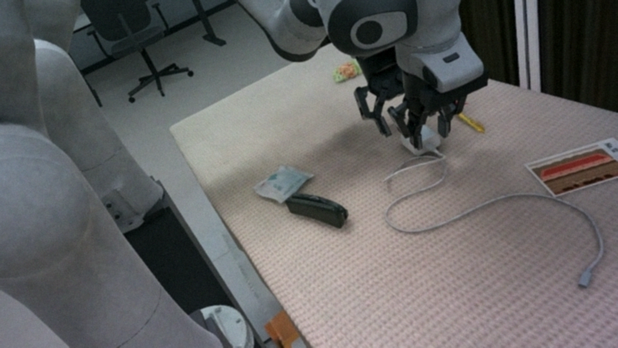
Q: What's the length of the vector from the green snack bag at [349, 66] to the charging cable at [584, 276]? A rough figure will do.
A: 0.81 m
Q: Which is at a greater distance from the camera, the black stapler at [318, 204] or the charging cable at [584, 276]?
A: The black stapler
Q: Given the green snack bag at [349, 66] and the illustrated card at [554, 170], return the one closer to the camera.
A: The illustrated card
